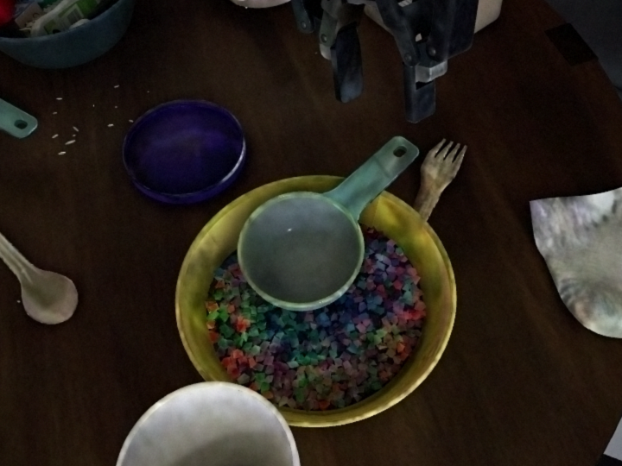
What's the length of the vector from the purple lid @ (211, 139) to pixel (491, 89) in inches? 9.6 inches
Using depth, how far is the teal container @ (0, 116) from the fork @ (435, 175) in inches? 13.6 inches
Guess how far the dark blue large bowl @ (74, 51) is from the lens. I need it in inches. 25.2 inches
